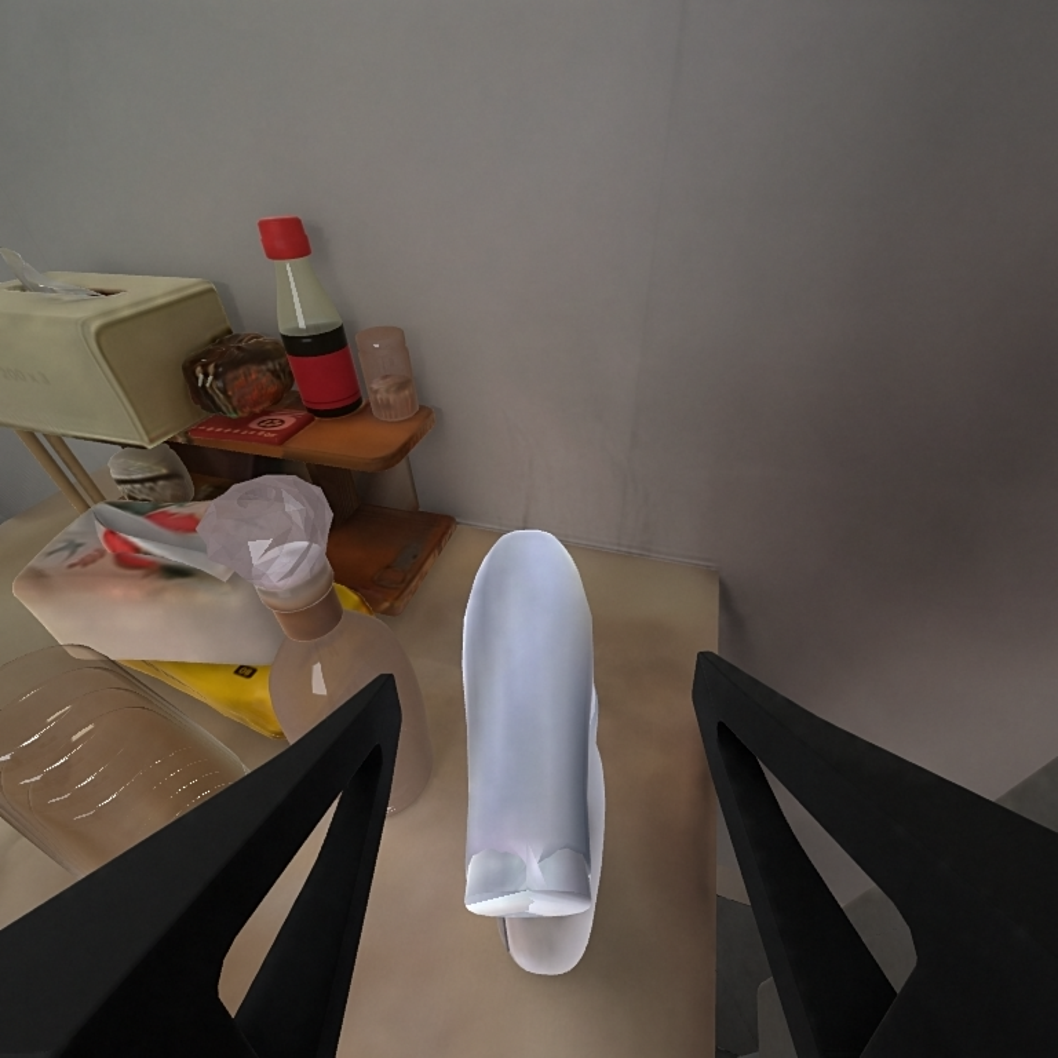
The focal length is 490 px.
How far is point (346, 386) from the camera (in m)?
0.426
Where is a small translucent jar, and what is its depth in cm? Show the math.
Location: (387, 374)
Opposite edges: (365, 379), (411, 367)
Apparent span = √((411 - 365)² + (379 - 367)²) = 48 px
Actual span ≈ 4.0 cm
Distance from the camera = focal length · actual span / apparent span = 490 · 4.0 / 48 = 40.8 cm
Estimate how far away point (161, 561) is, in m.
0.300
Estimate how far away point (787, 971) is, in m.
0.076
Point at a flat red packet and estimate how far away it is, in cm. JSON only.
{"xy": [280, 429], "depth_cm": 41.0}
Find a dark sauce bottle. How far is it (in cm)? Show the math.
Location: (301, 296)
Opposite edges: (283, 346), (344, 326)
Apparent span = √((344 - 283)² + (346 - 326)²) = 64 px
Actual span ≈ 5.2 cm
Distance from the camera = focal length · actual span / apparent span = 490 · 5.2 / 64 = 39.8 cm
